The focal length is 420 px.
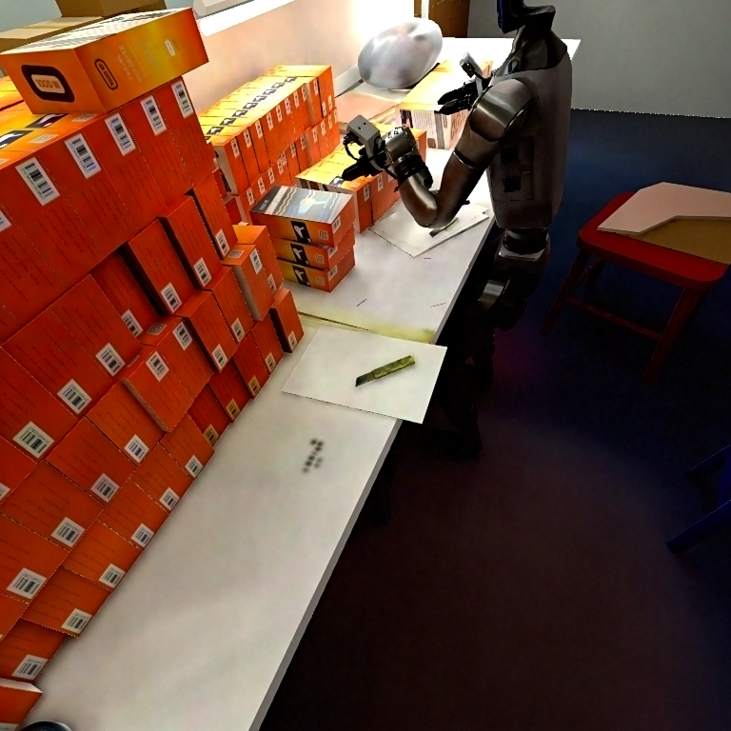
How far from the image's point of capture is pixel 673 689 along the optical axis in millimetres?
1006

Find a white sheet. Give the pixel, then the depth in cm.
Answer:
(357, 356), 78.4 cm

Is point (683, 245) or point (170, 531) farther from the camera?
point (683, 245)

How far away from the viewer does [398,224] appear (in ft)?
3.539

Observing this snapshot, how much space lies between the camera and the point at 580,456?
1.423 m

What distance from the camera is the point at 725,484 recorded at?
1123mm

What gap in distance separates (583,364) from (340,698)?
139.9cm

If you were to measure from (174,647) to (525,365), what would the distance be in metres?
1.524

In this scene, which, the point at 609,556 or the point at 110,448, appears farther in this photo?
the point at 609,556

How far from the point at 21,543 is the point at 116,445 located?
0.412 ft

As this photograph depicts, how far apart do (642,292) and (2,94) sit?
2226 millimetres

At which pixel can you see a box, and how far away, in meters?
(88,199), 0.433 meters

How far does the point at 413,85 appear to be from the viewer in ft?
5.994

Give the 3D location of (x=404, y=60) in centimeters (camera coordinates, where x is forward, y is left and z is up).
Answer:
(163.9, -14.9, 117.7)

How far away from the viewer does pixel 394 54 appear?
1.626 m

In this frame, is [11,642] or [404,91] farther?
[404,91]

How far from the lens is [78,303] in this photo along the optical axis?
0.438m

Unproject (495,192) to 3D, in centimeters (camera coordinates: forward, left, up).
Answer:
(83.7, -25.6, 34.0)

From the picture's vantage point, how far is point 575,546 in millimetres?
1234
